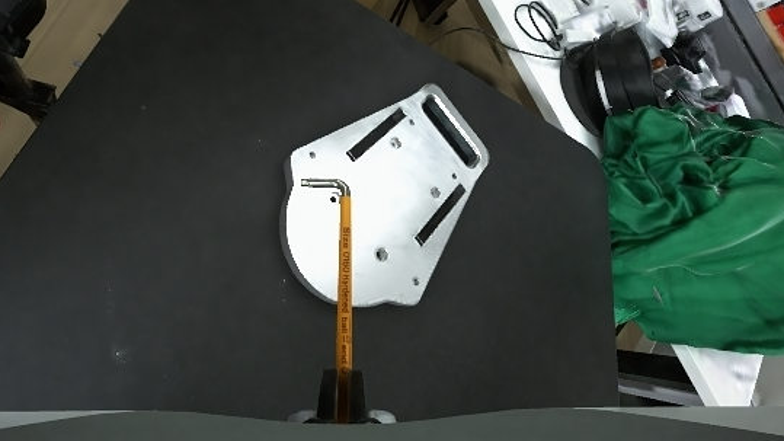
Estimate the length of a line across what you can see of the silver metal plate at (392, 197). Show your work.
Physical span: about 18.0 cm
Edges: (347, 125), (427, 285)
Apparent span = sqrt((427 - 347)^2 + (285 - 125)^2) = 179 px
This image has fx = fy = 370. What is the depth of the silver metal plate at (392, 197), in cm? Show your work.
Depth = focal length * physical span / apparent span = 370 * 18.0 / 179 = 37.2 cm
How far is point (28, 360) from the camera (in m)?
0.240
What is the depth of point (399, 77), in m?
0.460
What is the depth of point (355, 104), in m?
0.418
